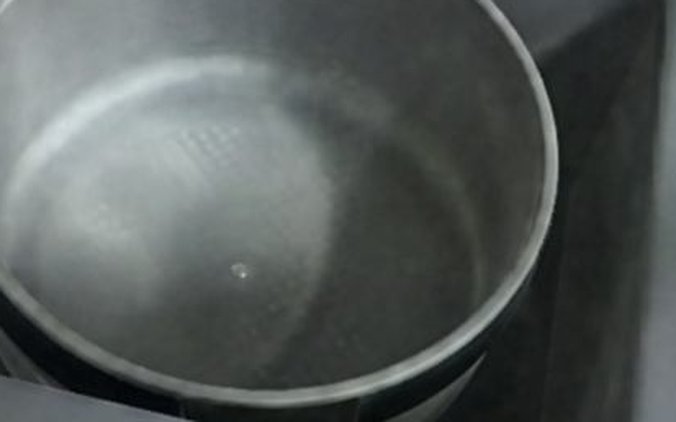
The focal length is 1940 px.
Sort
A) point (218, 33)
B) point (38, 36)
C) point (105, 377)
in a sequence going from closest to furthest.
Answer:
point (105, 377)
point (38, 36)
point (218, 33)

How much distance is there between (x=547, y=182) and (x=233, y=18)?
3.86 inches

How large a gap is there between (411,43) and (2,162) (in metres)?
0.096

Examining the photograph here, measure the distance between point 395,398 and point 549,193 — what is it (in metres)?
0.054

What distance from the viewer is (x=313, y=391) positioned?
0.362 metres

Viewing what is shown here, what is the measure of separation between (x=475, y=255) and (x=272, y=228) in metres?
0.047

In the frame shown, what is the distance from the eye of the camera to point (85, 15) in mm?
431

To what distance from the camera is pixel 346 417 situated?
0.362 m

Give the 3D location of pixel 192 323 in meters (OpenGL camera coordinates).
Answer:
(-0.032, -0.025, -0.431)

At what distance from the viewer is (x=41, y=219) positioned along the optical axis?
0.440 metres

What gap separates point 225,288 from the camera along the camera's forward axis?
1.432ft

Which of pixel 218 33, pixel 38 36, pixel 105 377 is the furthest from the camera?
pixel 218 33

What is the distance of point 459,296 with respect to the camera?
0.439 metres

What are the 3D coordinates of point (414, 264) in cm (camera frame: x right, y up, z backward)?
(1.8, -1.2, -44.6)

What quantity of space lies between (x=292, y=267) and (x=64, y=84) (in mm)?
67

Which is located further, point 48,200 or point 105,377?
point 48,200

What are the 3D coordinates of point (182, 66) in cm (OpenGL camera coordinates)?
(-3.7, 3.5, -46.1)

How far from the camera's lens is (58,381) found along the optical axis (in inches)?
14.91

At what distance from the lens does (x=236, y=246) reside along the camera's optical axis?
44.3 centimetres

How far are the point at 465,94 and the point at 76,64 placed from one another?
0.292 ft

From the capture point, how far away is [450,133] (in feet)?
1.463

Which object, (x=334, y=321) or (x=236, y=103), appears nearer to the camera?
(x=334, y=321)
